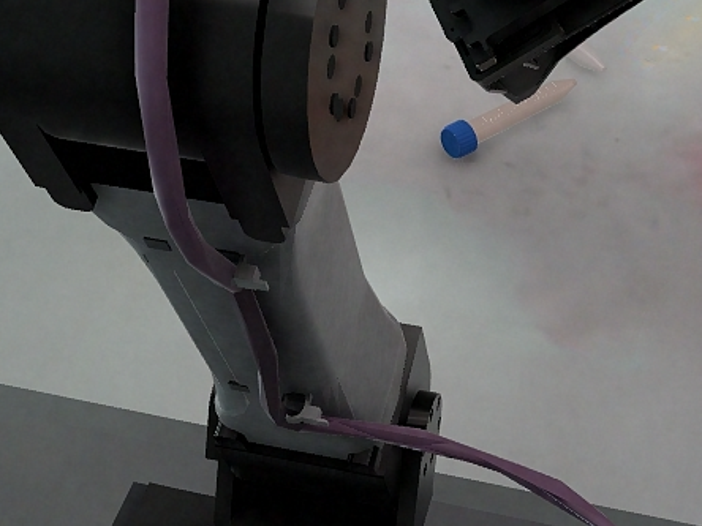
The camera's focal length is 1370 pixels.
1. Does the blue capped test tube near <551, 89> or the spot at pixel <230, 93> sit farther from the camera?
the blue capped test tube near <551, 89>
2. Does the spot at pixel <446, 150> or the spot at pixel <169, 98> sit farther from the camera?
the spot at pixel <446, 150>
3. Tell me the distance from the viewpoint to the spot at pixel <203, 78>. Spell it out.
two hundred eighty-seven millimetres
